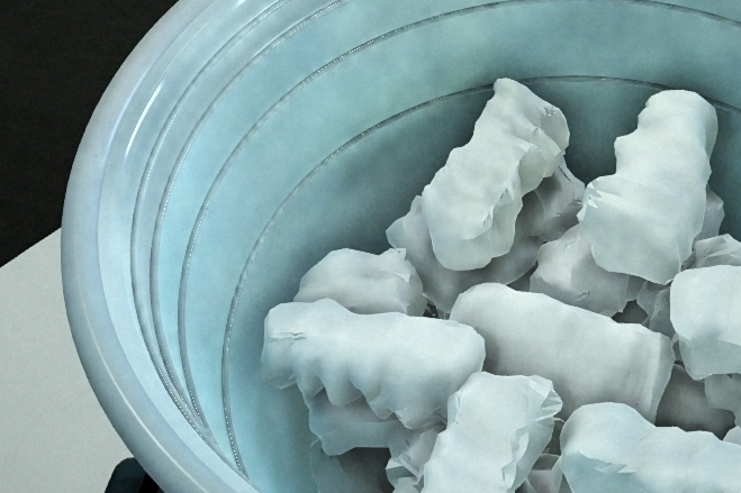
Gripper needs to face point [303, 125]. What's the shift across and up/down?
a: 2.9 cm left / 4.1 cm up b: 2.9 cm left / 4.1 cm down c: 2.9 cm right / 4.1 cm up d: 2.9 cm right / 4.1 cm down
a
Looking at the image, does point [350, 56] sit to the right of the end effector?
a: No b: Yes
a
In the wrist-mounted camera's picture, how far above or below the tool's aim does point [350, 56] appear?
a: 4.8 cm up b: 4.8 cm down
a
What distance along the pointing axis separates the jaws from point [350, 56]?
1.4 cm
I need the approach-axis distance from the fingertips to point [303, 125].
1.0 cm
